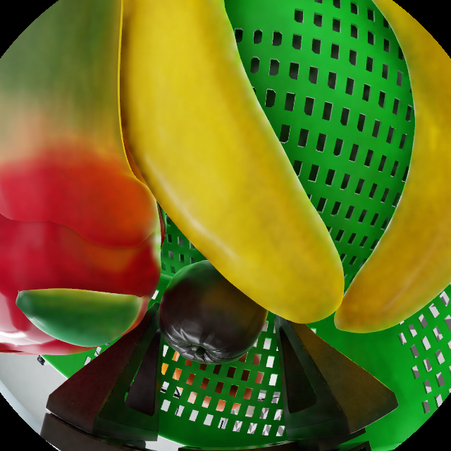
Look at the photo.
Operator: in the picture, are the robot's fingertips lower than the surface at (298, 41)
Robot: Yes.
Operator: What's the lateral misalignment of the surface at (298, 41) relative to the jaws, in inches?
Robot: Should be 1.2 inches to the right.
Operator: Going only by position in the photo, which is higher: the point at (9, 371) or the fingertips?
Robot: In the photo, the fingertips appear higher than the point at (9, 371).
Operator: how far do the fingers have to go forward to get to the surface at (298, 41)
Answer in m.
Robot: Around 0.007 meters forward.
